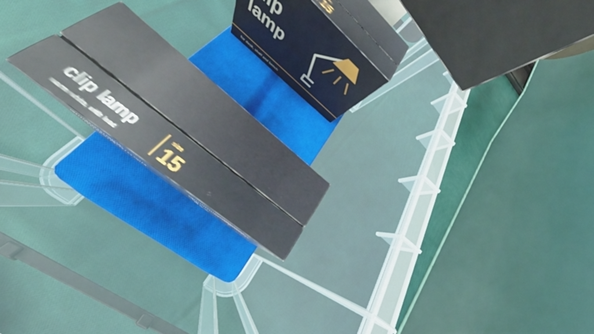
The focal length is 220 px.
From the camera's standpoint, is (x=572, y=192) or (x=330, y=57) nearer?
(x=330, y=57)

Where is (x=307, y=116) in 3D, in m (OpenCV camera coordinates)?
(0.011, -0.056, 0.239)

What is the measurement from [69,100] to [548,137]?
2.044 ft

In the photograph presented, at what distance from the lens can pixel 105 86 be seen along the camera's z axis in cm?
9.4

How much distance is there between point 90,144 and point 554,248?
49.4cm

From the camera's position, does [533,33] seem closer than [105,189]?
Yes

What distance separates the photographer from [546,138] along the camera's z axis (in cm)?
38.9

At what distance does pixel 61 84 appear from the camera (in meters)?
0.088

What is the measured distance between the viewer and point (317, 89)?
21.9cm

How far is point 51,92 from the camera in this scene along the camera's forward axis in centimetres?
8.6

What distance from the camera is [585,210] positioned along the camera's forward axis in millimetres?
275

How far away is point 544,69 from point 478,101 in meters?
0.268

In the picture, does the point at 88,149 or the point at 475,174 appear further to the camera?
the point at 475,174

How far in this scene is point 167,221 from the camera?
168 millimetres

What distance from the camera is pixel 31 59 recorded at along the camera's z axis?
0.281 ft

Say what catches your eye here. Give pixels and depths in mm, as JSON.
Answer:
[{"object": "black box", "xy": [237, 166], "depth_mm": 110}]

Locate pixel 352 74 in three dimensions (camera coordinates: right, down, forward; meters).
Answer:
(0.047, -0.079, 0.185)
